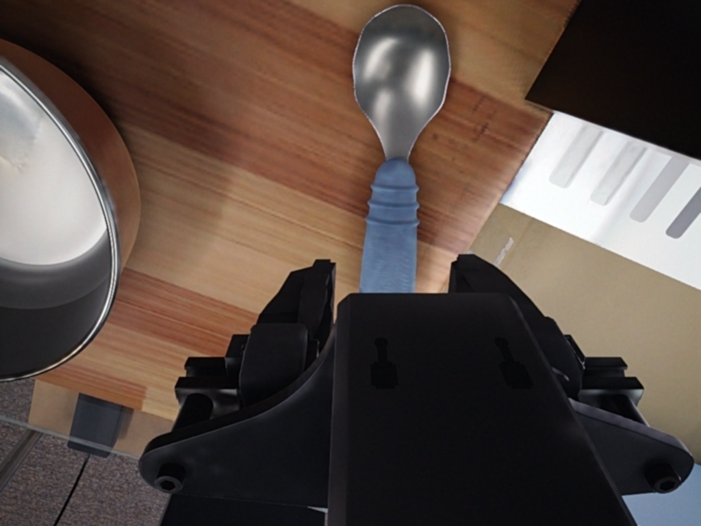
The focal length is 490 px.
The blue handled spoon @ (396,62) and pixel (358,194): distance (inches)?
1.9 inches
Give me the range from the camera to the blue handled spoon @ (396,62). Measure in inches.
6.5 inches
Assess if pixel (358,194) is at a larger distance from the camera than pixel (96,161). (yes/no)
Yes
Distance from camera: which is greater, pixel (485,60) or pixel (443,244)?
Pixel (443,244)
